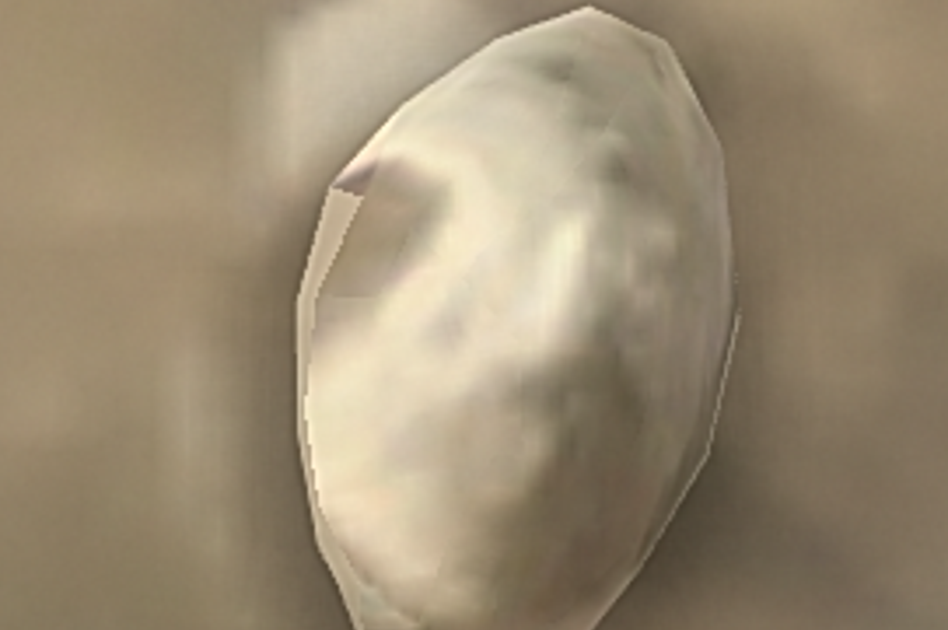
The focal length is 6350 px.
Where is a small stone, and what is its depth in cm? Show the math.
Pixel: (529, 372)
Endpoints: (298, 349), (734, 349)
Apparent span = 734 − 298 = 436 px
True span ≈ 4.5 cm
Depth = focal length × true span ÷ apparent span = 6350 × 4.5 ÷ 436 = 65.5 cm
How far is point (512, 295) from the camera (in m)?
0.62
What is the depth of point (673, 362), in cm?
63.1
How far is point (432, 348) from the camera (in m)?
0.62
